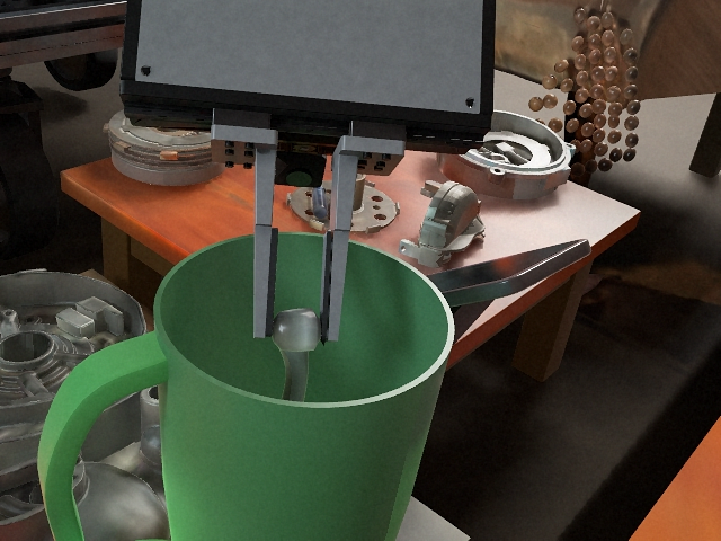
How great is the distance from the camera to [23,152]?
0.750 m

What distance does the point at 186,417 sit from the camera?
12.27 inches

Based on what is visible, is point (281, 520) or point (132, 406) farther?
point (132, 406)

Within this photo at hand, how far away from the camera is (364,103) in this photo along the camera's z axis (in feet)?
1.104

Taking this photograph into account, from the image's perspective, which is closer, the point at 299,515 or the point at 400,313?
the point at 299,515

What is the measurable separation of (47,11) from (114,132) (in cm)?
11.6

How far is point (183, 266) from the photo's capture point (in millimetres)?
353

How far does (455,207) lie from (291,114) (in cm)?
27.4

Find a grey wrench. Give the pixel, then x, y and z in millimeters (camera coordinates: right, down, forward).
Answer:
(303, 334), at (-23, 26, 334)

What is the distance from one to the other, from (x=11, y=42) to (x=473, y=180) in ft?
1.302

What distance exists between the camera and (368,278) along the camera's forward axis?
0.392m

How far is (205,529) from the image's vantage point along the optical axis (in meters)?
0.338

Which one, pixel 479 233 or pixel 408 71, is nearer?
pixel 408 71

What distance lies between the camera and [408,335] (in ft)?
1.263

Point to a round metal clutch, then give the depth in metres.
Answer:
[144,134], 0.656 metres

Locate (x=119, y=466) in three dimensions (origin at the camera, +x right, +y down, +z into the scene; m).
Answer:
(-0.141, 0.114, 0.479)

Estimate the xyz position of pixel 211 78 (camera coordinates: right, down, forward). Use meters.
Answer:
(-0.060, -0.077, 0.328)

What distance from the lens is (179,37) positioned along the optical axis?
0.328m

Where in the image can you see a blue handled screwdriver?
[319,200]

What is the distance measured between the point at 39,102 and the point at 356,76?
0.527m

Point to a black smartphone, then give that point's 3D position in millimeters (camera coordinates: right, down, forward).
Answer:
[527,263], at (87, -4, 427)
